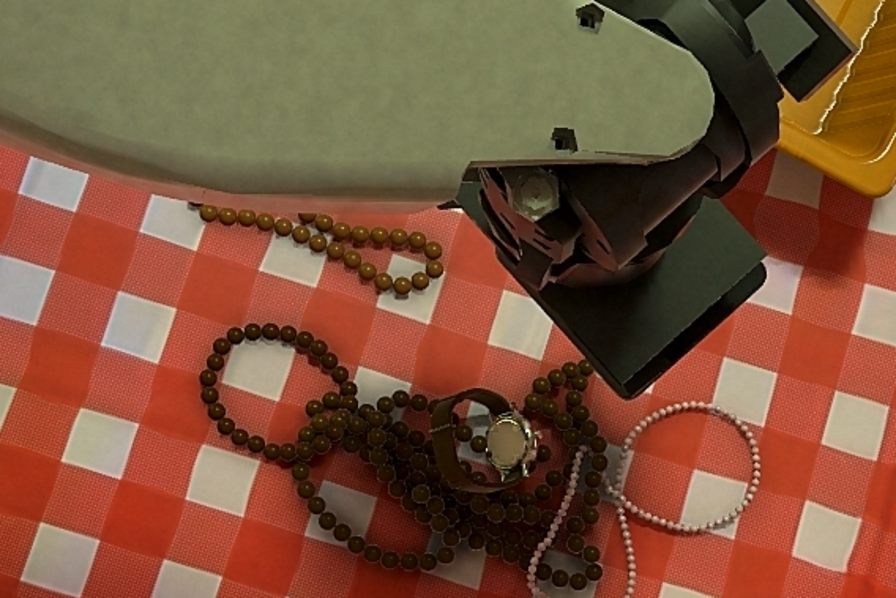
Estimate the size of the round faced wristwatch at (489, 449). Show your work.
Real size ≈ 4.4 cm
Edge pixels: (469, 389), (502, 488)
Size in the image = √((502 - 469)² + (488 - 389)²) = 104 px
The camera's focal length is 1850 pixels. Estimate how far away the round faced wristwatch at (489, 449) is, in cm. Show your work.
Depth = focal length × real size / size in the image = 1850 × 4.4 / 104 = 78.3 cm
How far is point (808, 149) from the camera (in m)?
0.786
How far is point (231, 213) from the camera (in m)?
0.802
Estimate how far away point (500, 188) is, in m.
0.472
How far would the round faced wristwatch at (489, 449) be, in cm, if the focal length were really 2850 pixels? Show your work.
Depth = focal length × real size / size in the image = 2850 × 4.4 / 104 = 120.6 cm
